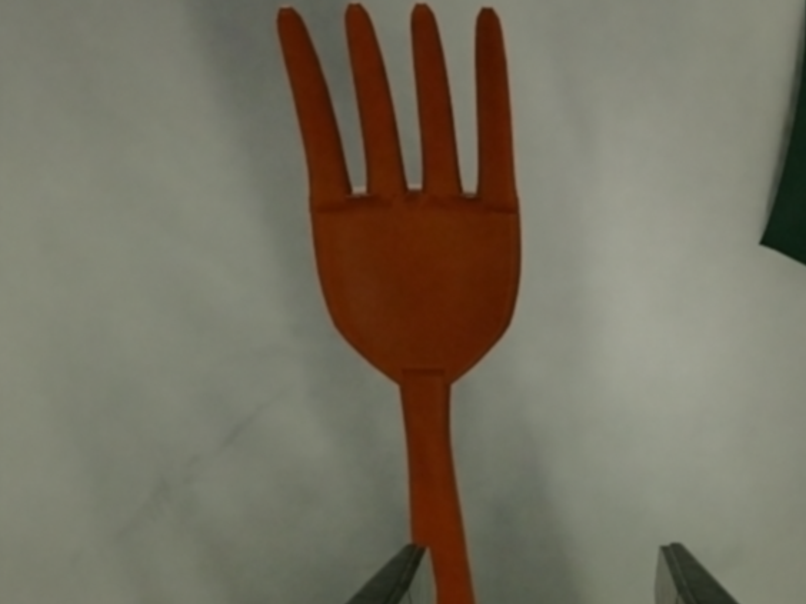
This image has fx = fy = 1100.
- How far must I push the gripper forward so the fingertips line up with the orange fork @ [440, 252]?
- 0.028 m.
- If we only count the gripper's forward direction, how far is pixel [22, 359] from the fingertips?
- 0.075 m.
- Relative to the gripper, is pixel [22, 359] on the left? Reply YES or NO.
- YES.
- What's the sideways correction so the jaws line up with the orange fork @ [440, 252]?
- Left: 0.013 m.
